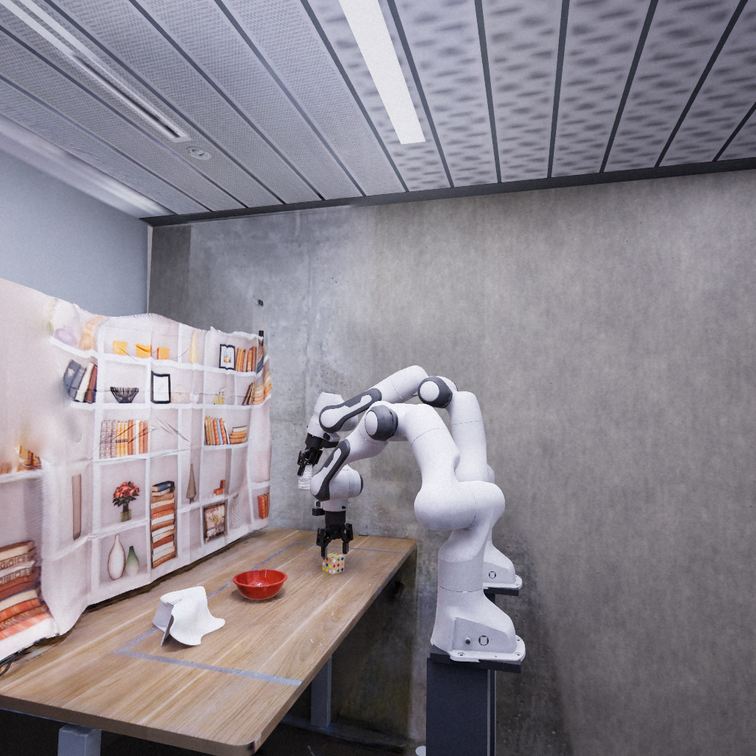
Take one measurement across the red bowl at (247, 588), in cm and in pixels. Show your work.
True size ≈ 13.9 cm
Edge pixels: (236, 584), (283, 584)
Size in the image = 283 - 236 = 47 px
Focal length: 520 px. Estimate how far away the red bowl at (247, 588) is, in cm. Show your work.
Distance = focal length · true size / size in the image = 520 · 13.9 / 47 = 153.8 cm
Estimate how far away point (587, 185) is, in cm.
222.1
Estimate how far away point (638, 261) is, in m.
2.145
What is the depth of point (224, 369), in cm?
207.2
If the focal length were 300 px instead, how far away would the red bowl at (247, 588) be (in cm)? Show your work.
Distance = focal length · true size / size in the image = 300 · 13.9 / 47 = 88.7 cm
